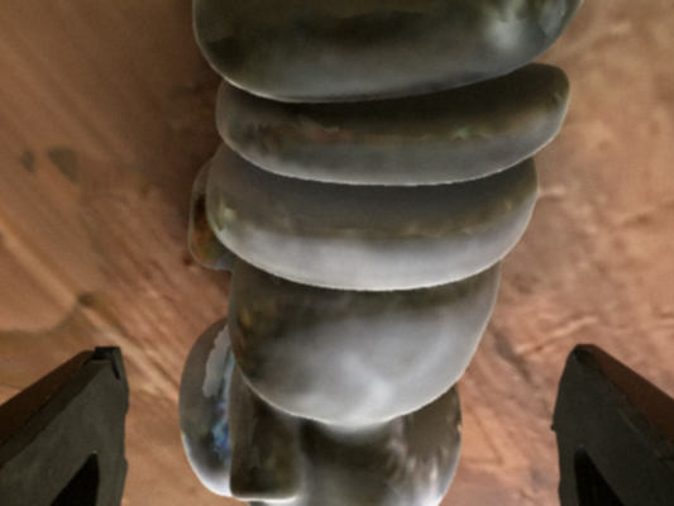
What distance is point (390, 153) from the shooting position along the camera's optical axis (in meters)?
0.068

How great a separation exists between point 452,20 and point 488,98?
0.037ft

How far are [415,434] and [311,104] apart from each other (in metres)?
0.051

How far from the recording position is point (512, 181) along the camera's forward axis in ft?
0.261

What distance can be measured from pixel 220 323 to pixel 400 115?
0.067 metres

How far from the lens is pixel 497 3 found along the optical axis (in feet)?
0.216

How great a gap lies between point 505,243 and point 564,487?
0.038 meters

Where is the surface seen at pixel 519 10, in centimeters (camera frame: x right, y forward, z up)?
(1.7, 6.7, 2.3)

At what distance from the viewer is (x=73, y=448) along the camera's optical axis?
84mm

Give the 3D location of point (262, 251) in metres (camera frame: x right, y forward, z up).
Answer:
(-0.008, 0.077, 0.000)

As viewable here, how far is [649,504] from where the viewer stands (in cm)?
6.9

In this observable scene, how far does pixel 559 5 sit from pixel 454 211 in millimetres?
23

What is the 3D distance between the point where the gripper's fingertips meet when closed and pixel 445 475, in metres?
0.021

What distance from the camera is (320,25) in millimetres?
64

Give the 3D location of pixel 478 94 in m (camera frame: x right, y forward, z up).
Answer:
(0.015, 0.074, 0.016)

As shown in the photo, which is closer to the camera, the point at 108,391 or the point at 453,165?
the point at 453,165

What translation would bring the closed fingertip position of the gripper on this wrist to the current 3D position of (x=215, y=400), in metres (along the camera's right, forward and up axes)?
(-0.020, 0.015, -0.005)

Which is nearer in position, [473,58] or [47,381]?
[473,58]

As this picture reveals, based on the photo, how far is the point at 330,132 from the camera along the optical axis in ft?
0.224

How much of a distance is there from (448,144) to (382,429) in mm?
44

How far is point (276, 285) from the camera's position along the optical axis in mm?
84

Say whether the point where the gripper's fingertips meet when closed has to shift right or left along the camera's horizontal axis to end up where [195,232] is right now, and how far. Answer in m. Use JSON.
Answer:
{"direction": "left", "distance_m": 0.020}

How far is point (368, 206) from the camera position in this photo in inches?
2.92
